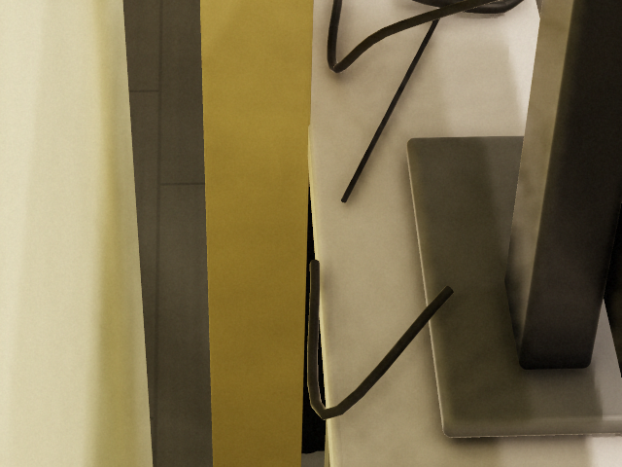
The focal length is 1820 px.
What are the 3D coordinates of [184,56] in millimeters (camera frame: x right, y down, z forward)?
(-153, -212, 2186)

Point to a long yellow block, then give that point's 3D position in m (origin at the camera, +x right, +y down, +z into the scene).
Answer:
(241, 292), at (-0.041, 0.035, 1.078)

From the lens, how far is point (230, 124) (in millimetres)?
985

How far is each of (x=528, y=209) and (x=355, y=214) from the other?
0.147m

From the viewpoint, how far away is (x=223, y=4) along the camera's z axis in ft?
3.047

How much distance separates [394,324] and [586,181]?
15.7 centimetres

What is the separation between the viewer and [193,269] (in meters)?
1.930

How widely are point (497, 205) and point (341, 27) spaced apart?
0.179m

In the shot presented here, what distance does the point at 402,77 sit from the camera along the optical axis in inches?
40.05

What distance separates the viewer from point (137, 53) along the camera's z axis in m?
2.189

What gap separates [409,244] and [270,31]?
0.133 m

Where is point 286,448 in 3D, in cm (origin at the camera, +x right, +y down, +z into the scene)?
(-1.6, 13.9, 118.2)

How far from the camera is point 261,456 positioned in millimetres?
1187

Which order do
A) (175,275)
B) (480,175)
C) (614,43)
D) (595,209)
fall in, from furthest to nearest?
(175,275) > (480,175) > (595,209) > (614,43)

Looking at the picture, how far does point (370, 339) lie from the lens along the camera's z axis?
87.5 cm

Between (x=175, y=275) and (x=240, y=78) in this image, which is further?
(x=175, y=275)

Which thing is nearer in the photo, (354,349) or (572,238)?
(572,238)

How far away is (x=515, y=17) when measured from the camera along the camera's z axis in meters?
1.058
